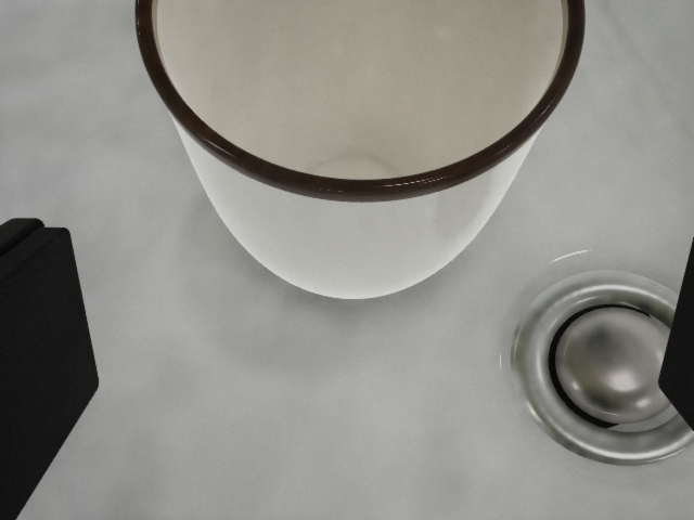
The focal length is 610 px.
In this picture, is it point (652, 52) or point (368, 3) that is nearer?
point (368, 3)

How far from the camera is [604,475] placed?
6.45 inches

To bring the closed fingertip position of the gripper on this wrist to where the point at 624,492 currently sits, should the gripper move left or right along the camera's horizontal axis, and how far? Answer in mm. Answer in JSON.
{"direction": "right", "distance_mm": 68}

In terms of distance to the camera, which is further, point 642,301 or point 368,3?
point 642,301

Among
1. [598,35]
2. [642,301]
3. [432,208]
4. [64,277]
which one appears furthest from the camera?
[598,35]

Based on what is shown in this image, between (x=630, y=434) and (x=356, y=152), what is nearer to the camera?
(x=630, y=434)

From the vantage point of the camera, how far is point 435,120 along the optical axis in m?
0.18

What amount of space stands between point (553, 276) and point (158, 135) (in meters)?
0.14

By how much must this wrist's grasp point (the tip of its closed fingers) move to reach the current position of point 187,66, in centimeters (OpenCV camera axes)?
(-3.7, -4.6, 5.1)

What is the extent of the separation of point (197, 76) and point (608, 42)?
14.6cm

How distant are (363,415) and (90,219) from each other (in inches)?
4.19

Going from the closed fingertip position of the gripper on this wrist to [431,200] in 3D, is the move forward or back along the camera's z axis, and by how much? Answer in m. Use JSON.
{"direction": "forward", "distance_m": 0.024}

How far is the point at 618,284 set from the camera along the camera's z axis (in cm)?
18.5

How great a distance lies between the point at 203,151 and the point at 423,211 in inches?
1.49

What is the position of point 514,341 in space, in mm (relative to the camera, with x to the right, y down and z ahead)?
(50, 24, 183)

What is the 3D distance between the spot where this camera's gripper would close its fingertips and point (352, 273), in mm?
53

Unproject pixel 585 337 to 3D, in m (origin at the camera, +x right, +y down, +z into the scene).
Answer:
(0.069, 0.023, 0.178)

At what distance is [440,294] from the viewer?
189mm

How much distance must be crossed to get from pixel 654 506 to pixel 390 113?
0.426ft

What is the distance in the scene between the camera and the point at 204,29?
0.434ft

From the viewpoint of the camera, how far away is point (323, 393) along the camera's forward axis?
0.18 metres

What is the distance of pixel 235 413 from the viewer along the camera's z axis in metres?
0.17

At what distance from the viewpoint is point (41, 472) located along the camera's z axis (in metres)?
0.06

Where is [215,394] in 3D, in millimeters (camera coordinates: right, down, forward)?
(-38, 39, 176)

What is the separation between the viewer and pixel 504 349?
0.18 meters

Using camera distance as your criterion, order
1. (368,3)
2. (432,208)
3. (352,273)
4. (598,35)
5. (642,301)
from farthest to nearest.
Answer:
(598,35) → (642,301) → (368,3) → (352,273) → (432,208)
